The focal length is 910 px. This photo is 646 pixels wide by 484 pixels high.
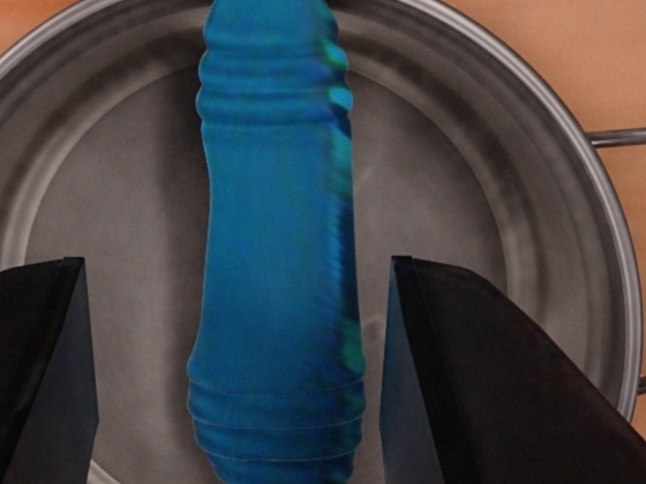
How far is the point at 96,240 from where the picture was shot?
0.474 ft

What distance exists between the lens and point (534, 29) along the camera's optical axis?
5.69 inches

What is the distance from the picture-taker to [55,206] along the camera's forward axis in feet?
0.471

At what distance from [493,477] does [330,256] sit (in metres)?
0.051

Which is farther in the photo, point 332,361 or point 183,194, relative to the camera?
point 183,194

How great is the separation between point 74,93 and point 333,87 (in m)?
0.049

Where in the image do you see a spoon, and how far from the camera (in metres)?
[291, 325], 0.119 metres

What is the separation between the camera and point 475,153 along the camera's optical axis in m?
0.145

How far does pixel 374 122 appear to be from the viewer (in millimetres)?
144

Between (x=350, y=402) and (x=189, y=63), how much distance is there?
5.8 centimetres

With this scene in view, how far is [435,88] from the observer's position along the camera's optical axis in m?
0.142

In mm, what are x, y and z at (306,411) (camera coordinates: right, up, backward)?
(-2, -24, -127)

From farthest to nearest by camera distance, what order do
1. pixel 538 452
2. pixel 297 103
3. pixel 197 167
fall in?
pixel 197 167
pixel 297 103
pixel 538 452

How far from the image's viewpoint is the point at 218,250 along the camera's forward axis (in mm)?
116

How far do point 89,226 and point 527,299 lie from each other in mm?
72

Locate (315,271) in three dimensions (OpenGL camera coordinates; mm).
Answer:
(-1, -4, -116)

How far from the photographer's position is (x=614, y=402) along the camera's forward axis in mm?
123

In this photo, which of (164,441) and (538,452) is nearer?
(538,452)
